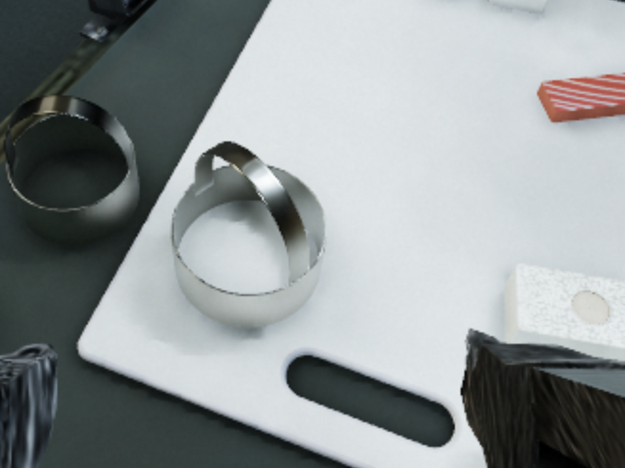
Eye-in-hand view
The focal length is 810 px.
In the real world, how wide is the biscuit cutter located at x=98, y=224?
Best guess: 6.7 cm.
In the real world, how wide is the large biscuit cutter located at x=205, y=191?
Best guess: 7.8 cm.
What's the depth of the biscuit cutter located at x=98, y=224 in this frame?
Roughly 41.5 cm.
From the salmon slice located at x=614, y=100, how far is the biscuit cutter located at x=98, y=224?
About 30.5 cm, straight-line.
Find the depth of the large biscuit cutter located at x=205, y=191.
It's about 41.6 cm away.
